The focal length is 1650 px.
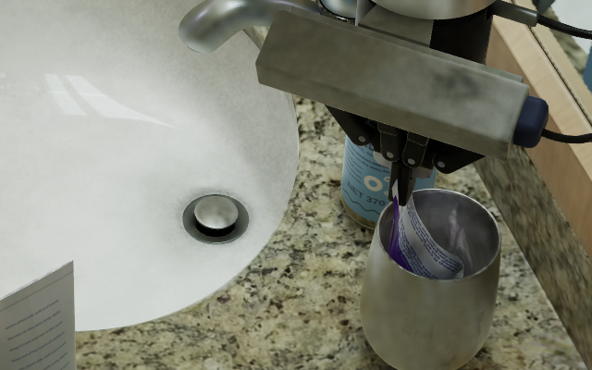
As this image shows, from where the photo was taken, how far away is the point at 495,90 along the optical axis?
81.3 cm

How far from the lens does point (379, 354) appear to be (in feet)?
3.530

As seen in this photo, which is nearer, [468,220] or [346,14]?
[468,220]

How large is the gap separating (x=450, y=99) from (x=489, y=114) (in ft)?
0.068

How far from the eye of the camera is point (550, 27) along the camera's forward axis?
0.876 metres

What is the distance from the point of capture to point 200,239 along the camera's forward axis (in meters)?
1.370

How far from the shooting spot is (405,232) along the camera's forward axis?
1.036 meters

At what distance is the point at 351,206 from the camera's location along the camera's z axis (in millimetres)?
1172

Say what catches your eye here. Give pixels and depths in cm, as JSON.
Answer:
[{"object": "sink drain stopper", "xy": [211, 208], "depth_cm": 138.3}]

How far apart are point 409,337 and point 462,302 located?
4.5 centimetres

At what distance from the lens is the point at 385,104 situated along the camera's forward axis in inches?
32.24

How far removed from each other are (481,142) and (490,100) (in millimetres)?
21

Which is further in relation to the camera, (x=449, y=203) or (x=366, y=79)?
(x=449, y=203)

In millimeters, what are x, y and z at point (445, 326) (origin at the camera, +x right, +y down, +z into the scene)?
(94, 89, 1032)

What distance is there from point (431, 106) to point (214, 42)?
432 mm

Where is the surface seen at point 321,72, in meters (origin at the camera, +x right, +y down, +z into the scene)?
(0.013, -0.057, 0.828)

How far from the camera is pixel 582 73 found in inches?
41.51

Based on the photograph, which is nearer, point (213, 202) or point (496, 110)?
point (496, 110)
